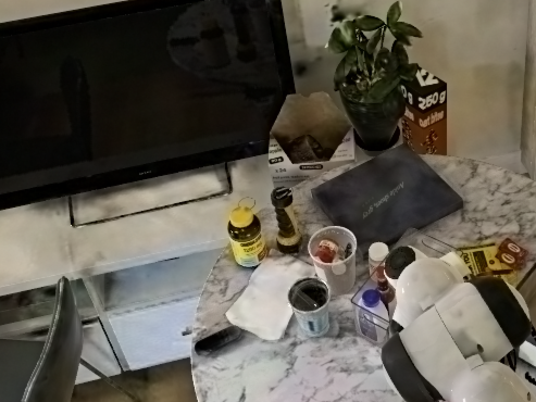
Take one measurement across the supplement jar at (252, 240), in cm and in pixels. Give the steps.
Real size: about 8.1 cm
Edges: (231, 246), (264, 238)
Size in pixels = sqrt((264 - 231)^2 + (246 - 238)^2) = 34 px
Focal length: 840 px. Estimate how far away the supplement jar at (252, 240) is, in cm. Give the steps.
Distance = focal length * real size / size in pixels = 840 * 8.1 / 34 = 200.1 cm
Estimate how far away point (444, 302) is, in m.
1.168
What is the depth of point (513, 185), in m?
2.259
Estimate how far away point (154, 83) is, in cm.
233.2
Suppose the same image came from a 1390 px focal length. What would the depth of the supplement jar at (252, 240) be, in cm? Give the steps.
Distance = focal length * real size / size in pixels = 1390 * 8.1 / 34 = 331.1 cm
